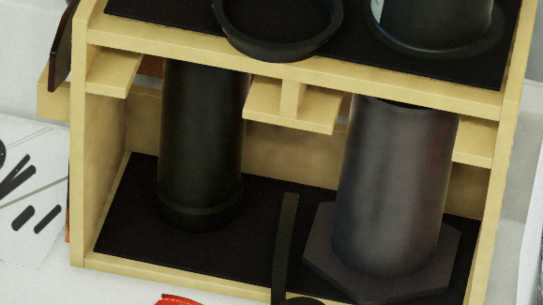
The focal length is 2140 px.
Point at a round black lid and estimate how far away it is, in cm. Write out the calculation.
Position in the image: (251, 48)
Opposite edges: (213, 13), (343, 13)
Apparent size = 343 - 213 = 130 px
True size ≈ 7.4 cm
Distance = focal length × true size / apparent size = 2140 × 7.4 / 130 = 121.8 cm
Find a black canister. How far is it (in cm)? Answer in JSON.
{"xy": [427, 14], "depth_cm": 119.9}
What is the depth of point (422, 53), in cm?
121.1
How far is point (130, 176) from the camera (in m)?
1.383
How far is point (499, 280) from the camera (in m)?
1.354
